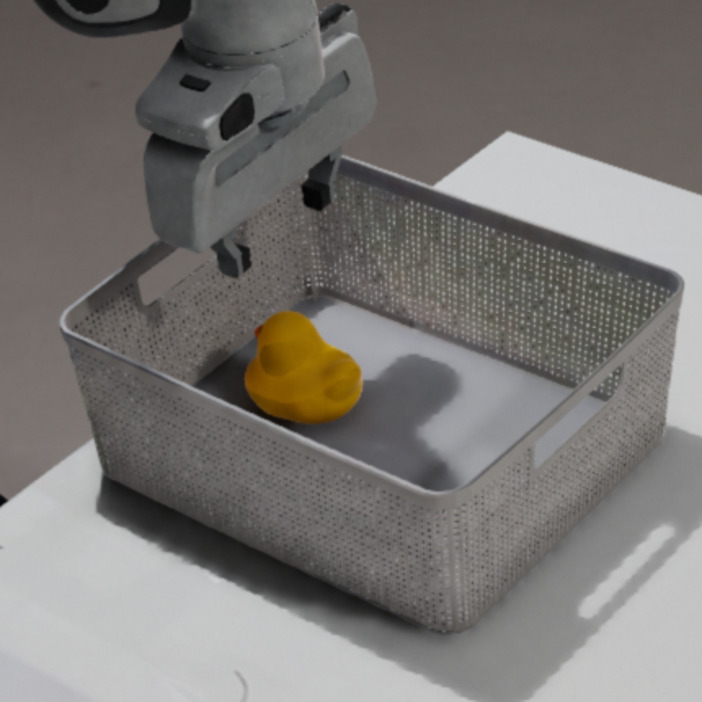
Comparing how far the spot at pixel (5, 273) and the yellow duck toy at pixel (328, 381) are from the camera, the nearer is the yellow duck toy at pixel (328, 381).
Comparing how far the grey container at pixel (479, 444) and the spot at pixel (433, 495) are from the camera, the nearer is the spot at pixel (433, 495).
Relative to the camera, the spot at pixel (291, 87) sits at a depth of 150 cm.
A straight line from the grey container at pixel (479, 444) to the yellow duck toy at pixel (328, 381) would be 11 cm long.
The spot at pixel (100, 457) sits 163 cm from the camera.
